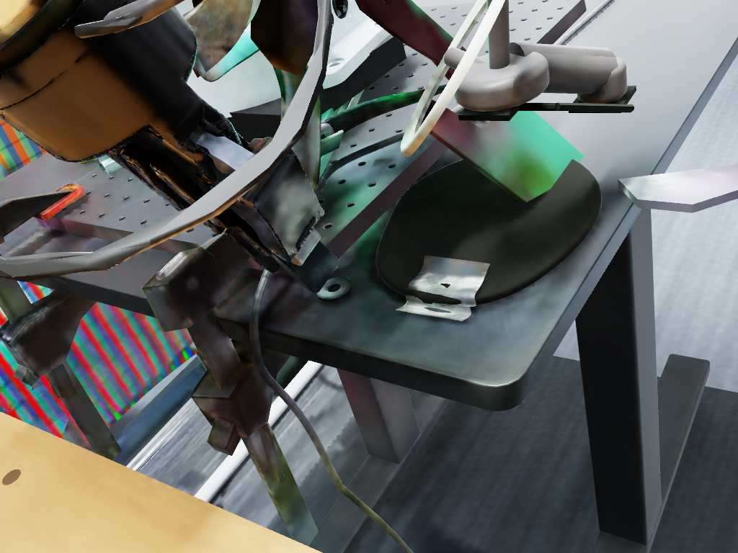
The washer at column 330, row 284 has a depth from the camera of 408mm.
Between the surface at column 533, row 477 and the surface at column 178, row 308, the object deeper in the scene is the surface at column 533, row 477.
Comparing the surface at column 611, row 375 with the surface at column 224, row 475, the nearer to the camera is the surface at column 611, row 375.
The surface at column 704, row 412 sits 1315mm from the camera.
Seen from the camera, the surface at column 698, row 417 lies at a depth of 1310mm.
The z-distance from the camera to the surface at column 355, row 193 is 469mm.
